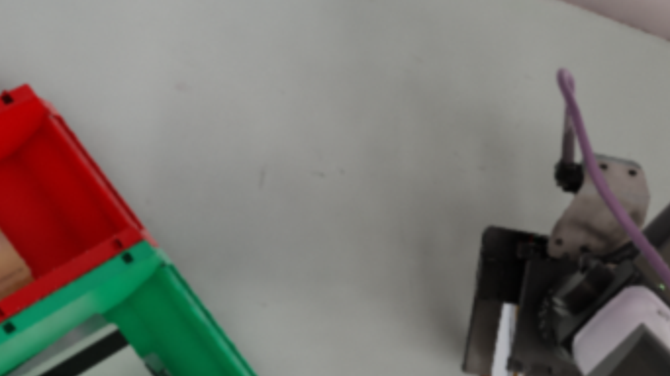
Input: Need the closer of the point at (669, 79) and the point at (431, 329) to the camera.
A: the point at (669, 79)
B: the point at (431, 329)
Output: B: the point at (431, 329)
Input: From where this photo was taken, how far away is the green bin at (130, 304)?
A: 50.5 cm
B: 98.0 cm
Output: B: 98.0 cm
Input: Please report the distance between the lens and the point at (322, 337).
A: 104.2 cm
B: 54.4 cm
Output: A: 104.2 cm
Input: What's the 3D distance the green bin at (130, 304) to the red bin at (53, 212)?
A: 16.4 cm
B: 7.9 cm
Output: B: 7.9 cm
Input: Give me the direct distance from the point at (431, 329) to the point at (200, 302).
A: 34.5 cm
B: 11.5 cm
C: 20.0 cm
Output: C: 20.0 cm
Input: Please determine whether the point at (67, 130) is closer to the camera than the point at (369, 32).
A: Yes
B: No
Output: A: Yes
Input: From this vantage point, how far off is the red bin at (53, 212)?
A: 59.1 cm
B: 98.9 cm
C: 165.7 cm
Output: B: 98.9 cm
Input: Along the viewing direction, how far away is the point at (200, 302)?
A: 149.0 cm
B: 63.0 cm
C: 41.0 cm
D: 96.9 cm
Output: D: 96.9 cm
